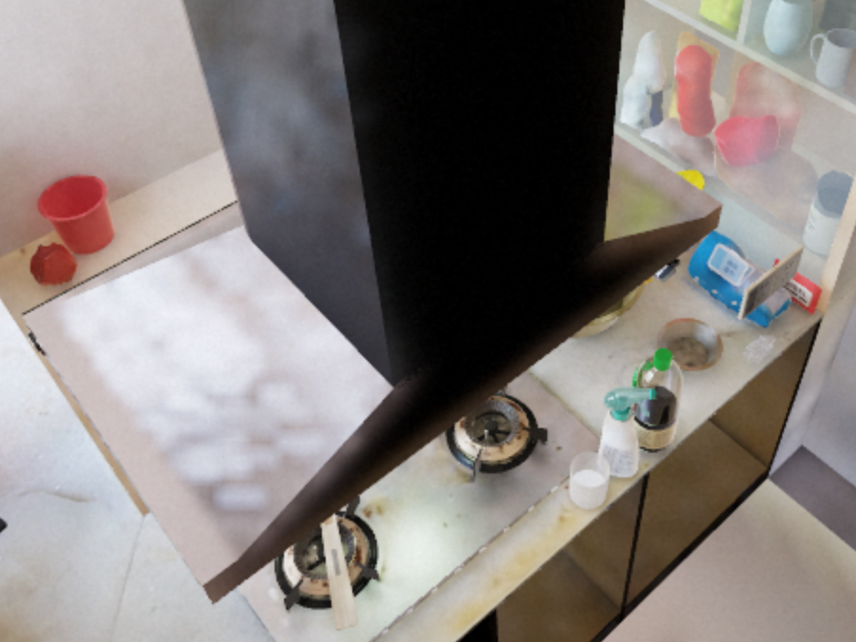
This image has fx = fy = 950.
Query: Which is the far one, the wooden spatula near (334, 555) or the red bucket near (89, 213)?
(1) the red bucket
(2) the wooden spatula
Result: (1) the red bucket
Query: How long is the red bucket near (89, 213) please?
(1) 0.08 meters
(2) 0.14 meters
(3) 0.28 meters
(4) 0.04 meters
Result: (3) 0.28 meters
